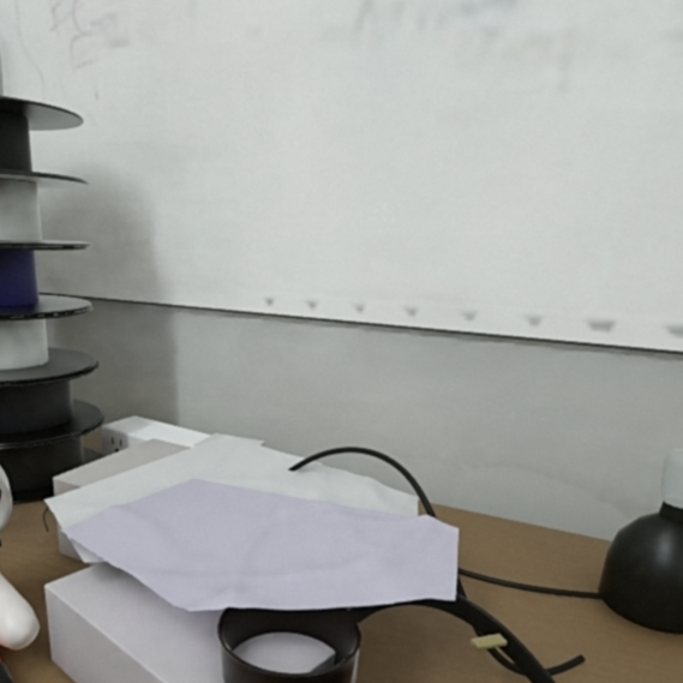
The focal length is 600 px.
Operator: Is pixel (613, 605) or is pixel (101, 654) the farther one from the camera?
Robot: Pixel (613, 605).
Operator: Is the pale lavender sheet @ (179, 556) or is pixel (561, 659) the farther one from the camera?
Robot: Pixel (561, 659).
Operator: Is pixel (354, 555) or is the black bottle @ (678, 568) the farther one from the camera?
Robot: The black bottle @ (678, 568).
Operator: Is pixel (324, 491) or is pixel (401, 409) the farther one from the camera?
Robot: Pixel (401, 409).
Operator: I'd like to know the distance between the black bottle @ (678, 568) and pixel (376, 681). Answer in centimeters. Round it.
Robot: 25 centimeters.
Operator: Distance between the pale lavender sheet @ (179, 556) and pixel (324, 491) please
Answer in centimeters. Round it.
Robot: 17 centimeters.
